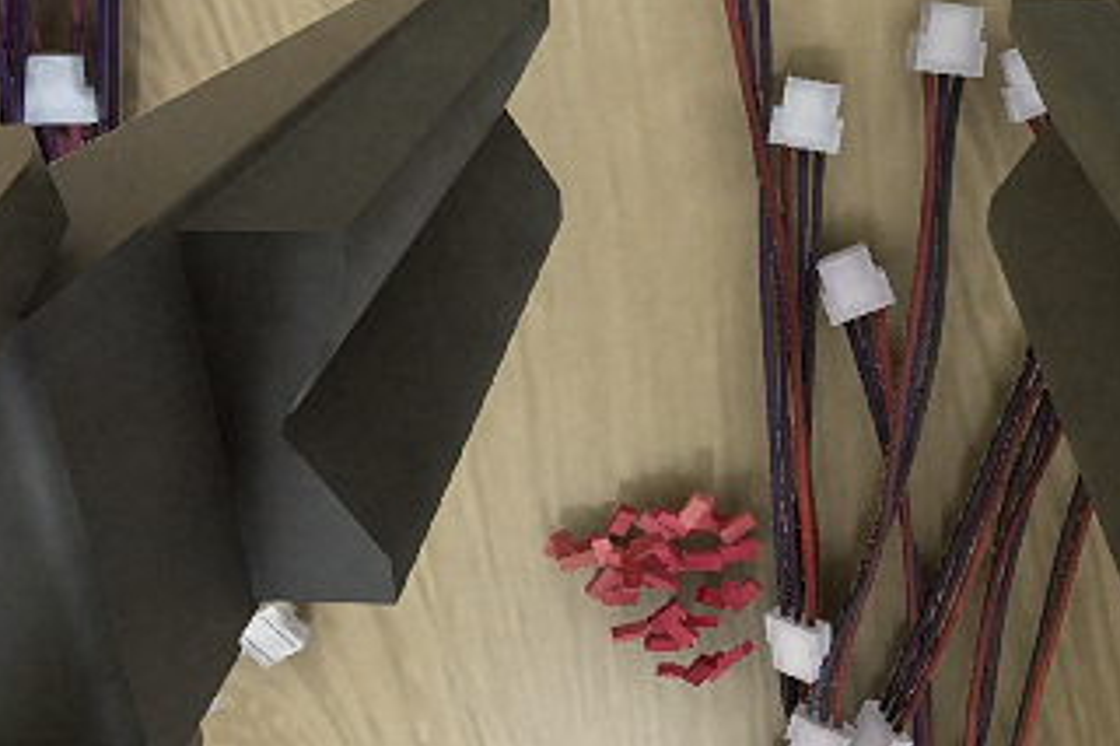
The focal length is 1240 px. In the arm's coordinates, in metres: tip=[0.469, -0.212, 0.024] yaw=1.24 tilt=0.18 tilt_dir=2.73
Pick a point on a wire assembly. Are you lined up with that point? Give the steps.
Wire assembly: pixel (887, 744)
Spot straight below the gripper: (769, 55)
Error right in the picture ≈ 0.022 m
Error up in the picture ≈ -0.108 m
Picture right, in the arm's axes = (cos(yaw), sin(yaw)) = (cos(1.24), sin(1.24)) = (0.325, 0.946)
Picture up, in the arm's axes = (-sin(yaw), cos(yaw)) = (-0.946, 0.325)
Move = error right × picture right + error up × picture up = 0.022 × (0.325, 0.946) + (-0.108) × (-0.946, 0.325) = (0.109, -0.014) m
Goal = tip + move = (0.469, -0.212) + (0.109, -0.014) = (0.578, -0.226) m
Length of the move = √(0.109² + (-0.014)²) = 0.110 m
Lined up (within 0.02 m)? 0.110 ≥ 0.02, so no
